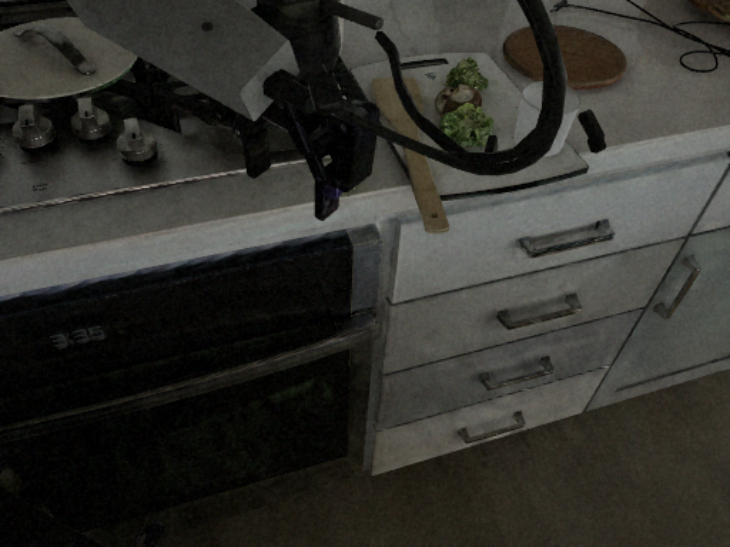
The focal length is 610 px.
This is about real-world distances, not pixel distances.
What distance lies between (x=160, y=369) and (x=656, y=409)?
1325 millimetres

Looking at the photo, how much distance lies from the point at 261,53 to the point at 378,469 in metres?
1.15

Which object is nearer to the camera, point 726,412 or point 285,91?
point 285,91

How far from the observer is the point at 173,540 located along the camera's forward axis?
4.346 ft

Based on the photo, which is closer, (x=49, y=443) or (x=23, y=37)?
(x=23, y=37)

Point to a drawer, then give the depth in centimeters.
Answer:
(586, 225), 90.4 centimeters

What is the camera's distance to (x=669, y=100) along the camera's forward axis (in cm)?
85.3

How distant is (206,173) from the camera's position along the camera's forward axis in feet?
2.27

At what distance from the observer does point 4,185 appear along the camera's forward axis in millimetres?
657

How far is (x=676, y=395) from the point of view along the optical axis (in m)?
1.63

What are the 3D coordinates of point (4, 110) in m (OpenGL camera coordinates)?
(-0.471, 0.214, -0.796)

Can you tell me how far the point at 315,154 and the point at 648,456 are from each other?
1421 mm

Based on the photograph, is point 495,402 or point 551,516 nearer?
point 495,402

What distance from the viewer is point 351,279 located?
802mm

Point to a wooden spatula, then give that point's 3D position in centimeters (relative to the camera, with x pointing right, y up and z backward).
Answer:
(425, 202), at (6.5, 7.6, -65.6)

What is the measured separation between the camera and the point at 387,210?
0.72 m

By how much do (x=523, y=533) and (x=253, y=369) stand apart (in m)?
0.88

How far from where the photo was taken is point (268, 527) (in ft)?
4.43

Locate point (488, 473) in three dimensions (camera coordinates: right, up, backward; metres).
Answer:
(0.296, -0.480, -1.459)
